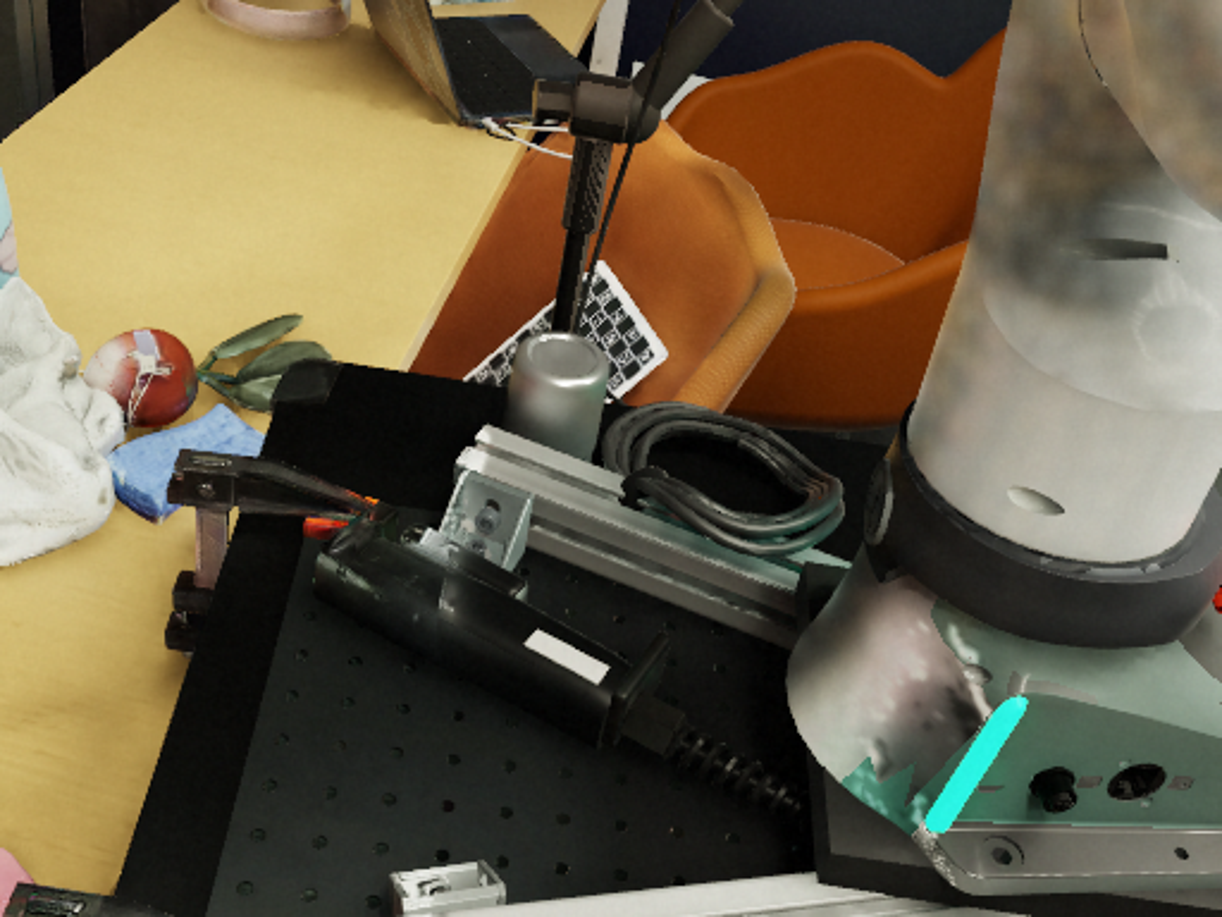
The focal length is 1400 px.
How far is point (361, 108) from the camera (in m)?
1.527
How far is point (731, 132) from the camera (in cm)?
211.8
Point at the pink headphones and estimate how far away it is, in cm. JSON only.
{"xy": [263, 22], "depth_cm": 161.0}
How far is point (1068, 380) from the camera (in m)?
0.456
